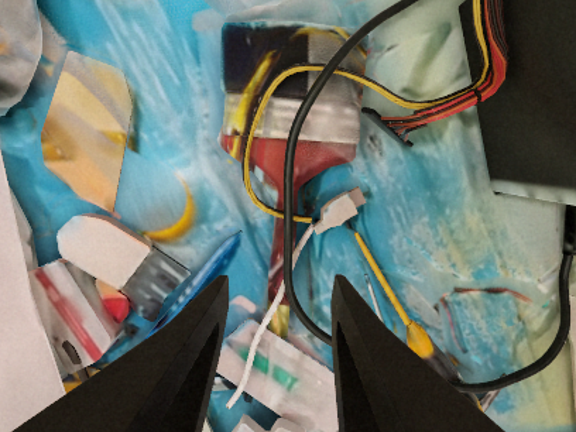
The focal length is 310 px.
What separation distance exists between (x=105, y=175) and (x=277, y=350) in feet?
0.633

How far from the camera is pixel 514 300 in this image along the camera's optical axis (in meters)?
0.265

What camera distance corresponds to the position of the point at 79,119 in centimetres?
24.1

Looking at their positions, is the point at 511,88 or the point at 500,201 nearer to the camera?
the point at 511,88

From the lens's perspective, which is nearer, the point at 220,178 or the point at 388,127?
the point at 388,127

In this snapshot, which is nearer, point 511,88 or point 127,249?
point 511,88

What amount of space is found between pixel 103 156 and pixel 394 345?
0.253m

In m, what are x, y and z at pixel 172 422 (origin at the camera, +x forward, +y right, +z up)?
(0.089, -0.029, -0.053)

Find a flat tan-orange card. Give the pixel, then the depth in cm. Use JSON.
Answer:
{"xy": [81, 124], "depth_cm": 24.2}

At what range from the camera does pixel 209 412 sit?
290 millimetres

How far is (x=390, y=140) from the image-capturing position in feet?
0.788

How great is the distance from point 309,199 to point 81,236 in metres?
0.177

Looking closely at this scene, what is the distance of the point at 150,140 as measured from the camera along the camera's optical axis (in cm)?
24.5

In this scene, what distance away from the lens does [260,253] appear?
0.857ft

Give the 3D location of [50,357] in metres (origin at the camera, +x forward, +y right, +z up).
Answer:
(0.243, -0.166, -0.097)

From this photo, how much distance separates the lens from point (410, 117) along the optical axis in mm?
187

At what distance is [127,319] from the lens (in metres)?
0.275

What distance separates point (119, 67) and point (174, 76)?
42 millimetres
